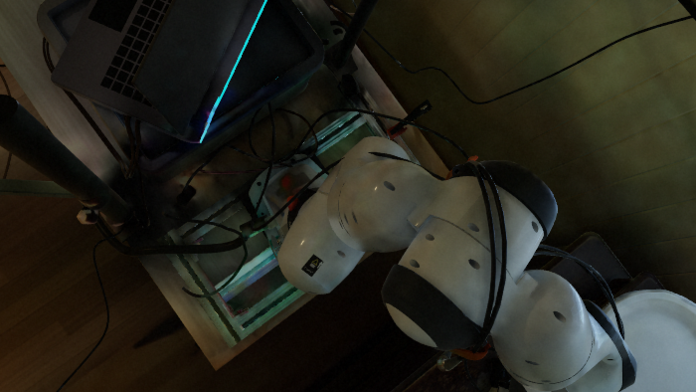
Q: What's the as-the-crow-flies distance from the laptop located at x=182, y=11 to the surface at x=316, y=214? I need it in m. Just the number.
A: 0.35
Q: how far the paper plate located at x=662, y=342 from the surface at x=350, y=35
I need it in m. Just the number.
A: 0.79
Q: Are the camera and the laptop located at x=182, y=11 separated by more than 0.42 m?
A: Yes.
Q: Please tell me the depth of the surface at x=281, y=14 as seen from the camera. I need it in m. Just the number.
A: 1.35
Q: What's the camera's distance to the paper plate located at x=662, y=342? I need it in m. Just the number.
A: 1.39
